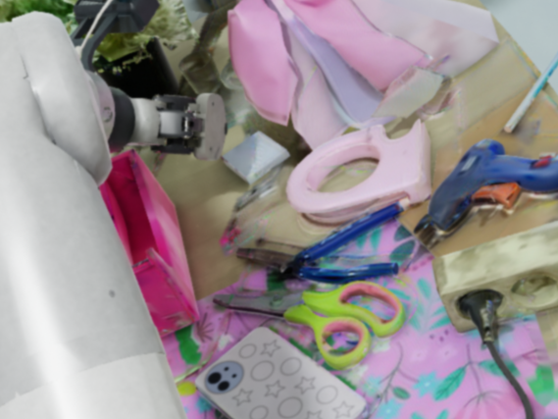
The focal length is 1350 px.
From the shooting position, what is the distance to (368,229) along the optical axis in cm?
121.3

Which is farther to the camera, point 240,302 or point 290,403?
point 240,302

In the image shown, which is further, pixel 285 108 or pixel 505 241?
pixel 285 108

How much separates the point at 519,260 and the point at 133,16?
0.383m

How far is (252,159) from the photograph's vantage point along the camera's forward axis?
1.337 meters

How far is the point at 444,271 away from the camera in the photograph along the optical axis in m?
1.073

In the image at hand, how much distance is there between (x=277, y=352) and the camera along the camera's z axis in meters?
1.145

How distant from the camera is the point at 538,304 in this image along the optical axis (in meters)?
1.072

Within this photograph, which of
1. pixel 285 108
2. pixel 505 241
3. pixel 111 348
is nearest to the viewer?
pixel 111 348

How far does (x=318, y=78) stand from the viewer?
1.281m

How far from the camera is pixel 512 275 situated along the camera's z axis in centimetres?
104.6

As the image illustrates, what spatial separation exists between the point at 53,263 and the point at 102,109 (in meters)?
0.449

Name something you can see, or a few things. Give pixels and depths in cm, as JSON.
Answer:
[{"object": "blue glue gun", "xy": [464, 184], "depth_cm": 116.8}, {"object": "light pink tape cutter", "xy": [380, 191], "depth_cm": 121.0}, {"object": "pink wrapped bouquet", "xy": [337, 26], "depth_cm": 121.2}, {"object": "phone", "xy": [268, 377], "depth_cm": 112.9}, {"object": "blue handled pliers", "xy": [344, 235], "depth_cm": 121.1}]

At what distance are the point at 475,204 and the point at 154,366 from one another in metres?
0.578

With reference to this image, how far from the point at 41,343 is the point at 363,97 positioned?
2.251 ft

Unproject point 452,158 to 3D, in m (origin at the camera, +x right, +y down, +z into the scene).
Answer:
(0.158, -0.046, 1.235)

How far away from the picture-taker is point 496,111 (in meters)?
1.256

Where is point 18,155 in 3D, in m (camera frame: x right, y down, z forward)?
(-0.129, -0.027, 0.668)
